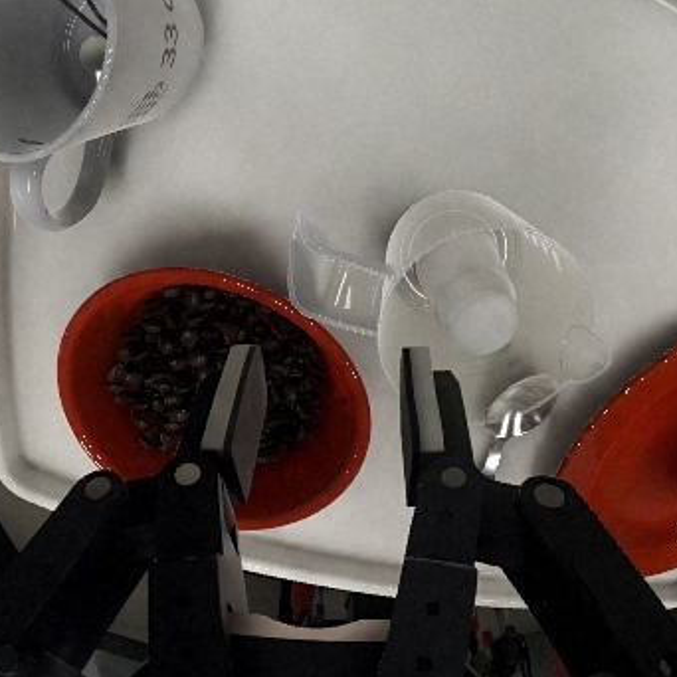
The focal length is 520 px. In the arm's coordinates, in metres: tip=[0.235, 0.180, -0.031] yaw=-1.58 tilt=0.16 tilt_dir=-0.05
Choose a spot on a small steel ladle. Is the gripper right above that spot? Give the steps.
Small steel ladle: pixel (94, 60)
Where the gripper would land: (340, 285)
Offset right in the picture ≈ -0.118 m
Offset up in the picture ≈ 0.090 m
Picture right, in the arm's axes = (cos(yaw), sin(yaw)) = (cos(-1.58), sin(-1.58)) = (-0.009, -1.000)
Picture up, in the arm's axes = (-sin(yaw), cos(yaw)) = (1.000, -0.009)
Move = offset right × picture right + offset up × picture up = -0.118 × (-0.009, -1.000) + 0.090 × (1.000, -0.009) = (0.091, 0.117) m
Target = tip + move = (0.235, 0.180) + (0.091, 0.117) = (0.326, 0.297) m
Length of the move = √(0.091² + 0.117²) = 0.148 m
Lined up (within 0.02 m)? 0.148 ≥ 0.02, so no
